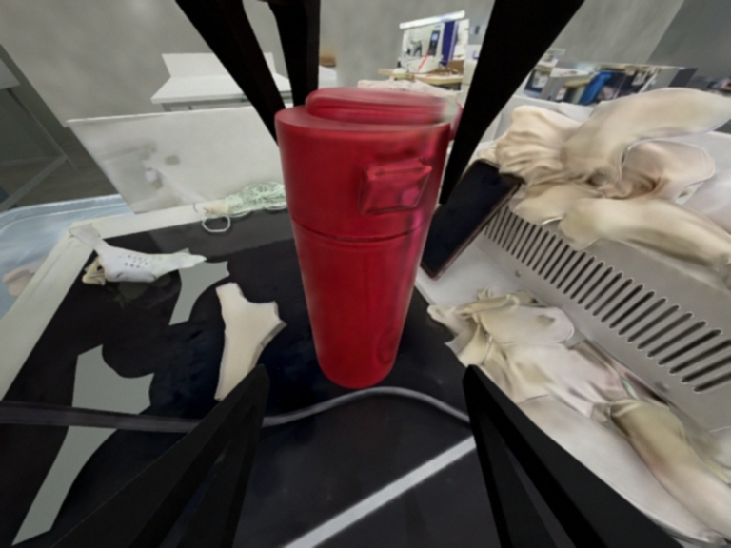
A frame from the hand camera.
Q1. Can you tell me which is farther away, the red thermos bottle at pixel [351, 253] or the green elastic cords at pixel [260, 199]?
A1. The green elastic cords.

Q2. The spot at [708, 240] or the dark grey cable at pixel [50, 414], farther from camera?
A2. The spot at [708, 240].

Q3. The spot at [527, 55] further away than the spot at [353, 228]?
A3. Nope.

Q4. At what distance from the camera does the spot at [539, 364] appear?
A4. 22 centimeters.

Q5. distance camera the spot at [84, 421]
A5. 10 centimeters.

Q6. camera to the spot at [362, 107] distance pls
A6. 7 centimeters.

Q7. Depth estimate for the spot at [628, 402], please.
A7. 19 centimeters.

